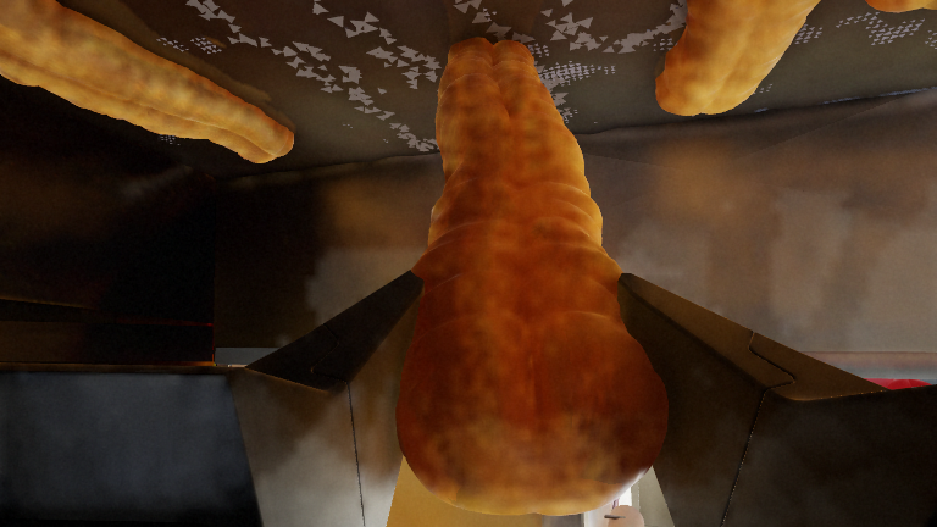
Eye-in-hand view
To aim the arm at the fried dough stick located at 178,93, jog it 15 cm to the left and 2 cm up.
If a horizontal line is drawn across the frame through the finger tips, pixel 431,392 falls below it.
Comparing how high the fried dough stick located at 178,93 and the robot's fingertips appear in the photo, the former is higher.
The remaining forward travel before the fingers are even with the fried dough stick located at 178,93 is 15 cm.
